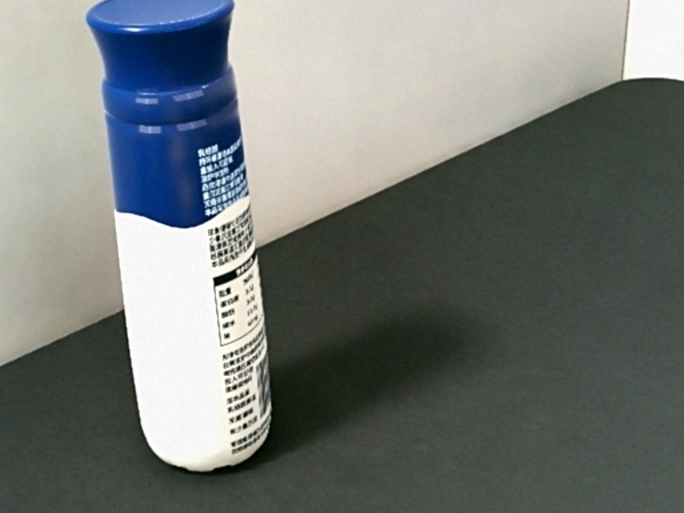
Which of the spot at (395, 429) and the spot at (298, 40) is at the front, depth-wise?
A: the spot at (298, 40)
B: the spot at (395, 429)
B
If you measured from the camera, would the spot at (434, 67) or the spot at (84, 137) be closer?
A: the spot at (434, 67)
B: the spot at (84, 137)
B
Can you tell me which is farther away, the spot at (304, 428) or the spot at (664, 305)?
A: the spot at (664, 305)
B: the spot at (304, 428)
A
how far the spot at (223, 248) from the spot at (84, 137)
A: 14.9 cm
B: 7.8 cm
A
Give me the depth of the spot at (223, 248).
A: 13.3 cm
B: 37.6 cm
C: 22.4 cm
B
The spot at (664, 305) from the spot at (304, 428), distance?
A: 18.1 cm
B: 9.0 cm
A
